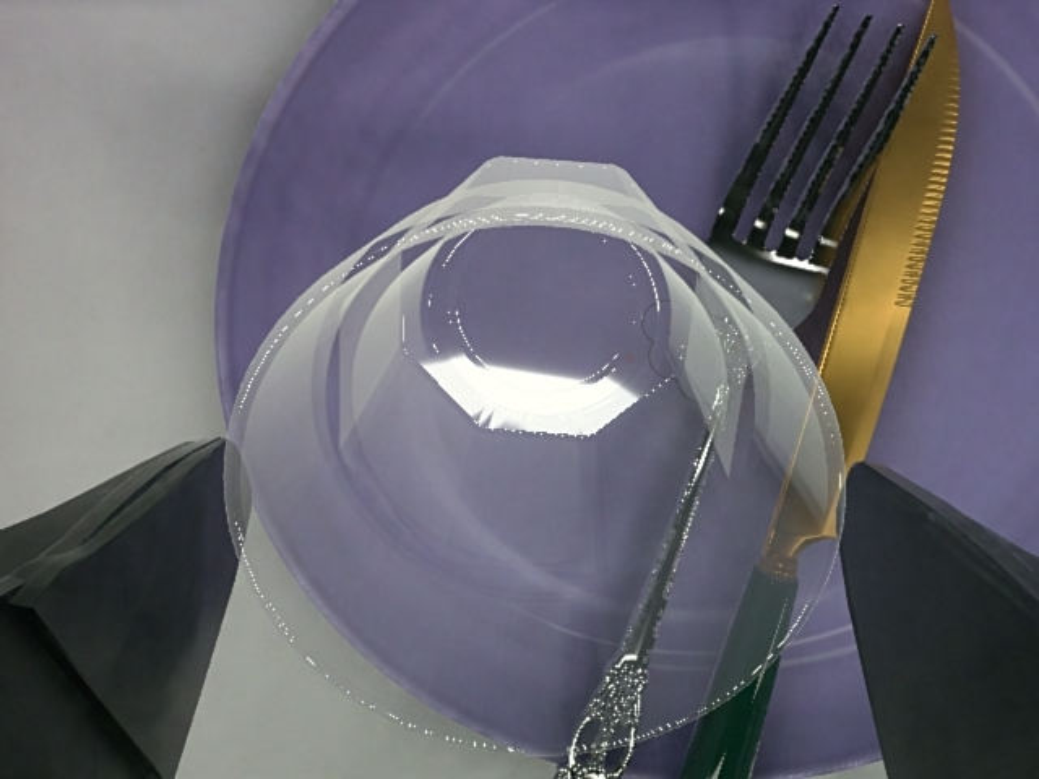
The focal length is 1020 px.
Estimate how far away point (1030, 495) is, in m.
0.227
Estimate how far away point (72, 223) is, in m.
0.221
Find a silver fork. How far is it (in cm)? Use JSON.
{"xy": [778, 271], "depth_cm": 21.0}
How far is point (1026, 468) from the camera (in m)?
0.225
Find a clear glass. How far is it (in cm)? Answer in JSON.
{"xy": [525, 430], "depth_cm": 22.0}
